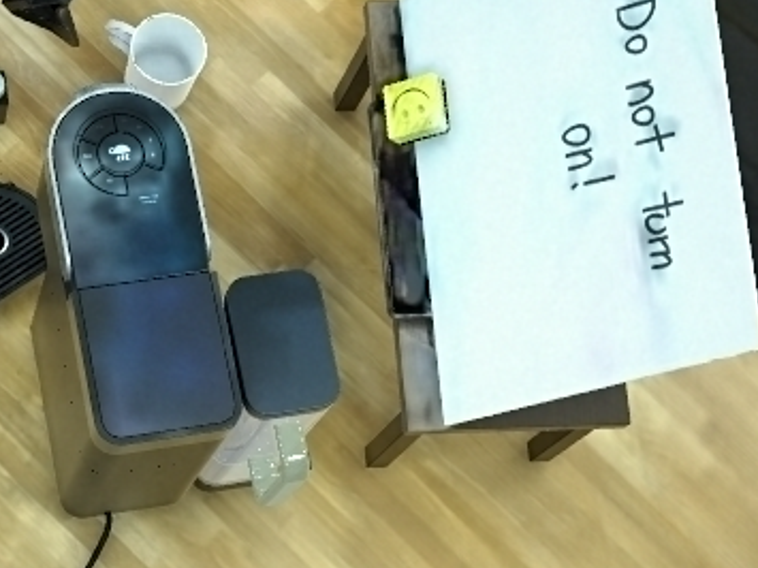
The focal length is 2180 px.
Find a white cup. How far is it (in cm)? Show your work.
Position in the image: (171, 54)
Edges: (106, 24), (198, 73)
Size in pixels = sqrt((198 - 106)**2 + (73 - 24)**2) = 104 px
Physical size ~ 10.1 cm
Distance = focal length * physical size / size in pixels = 2180 * 10.1 / 104 = 211.7 cm
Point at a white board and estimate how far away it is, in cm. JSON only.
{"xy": [596, 18], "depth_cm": 180.2}
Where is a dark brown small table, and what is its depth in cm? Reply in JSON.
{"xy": [566, 421], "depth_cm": 187.3}
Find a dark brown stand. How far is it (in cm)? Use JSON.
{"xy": [404, 263], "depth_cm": 188.6}
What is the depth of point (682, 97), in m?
1.74
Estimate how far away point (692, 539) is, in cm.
206.8
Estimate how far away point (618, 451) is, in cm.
208.2
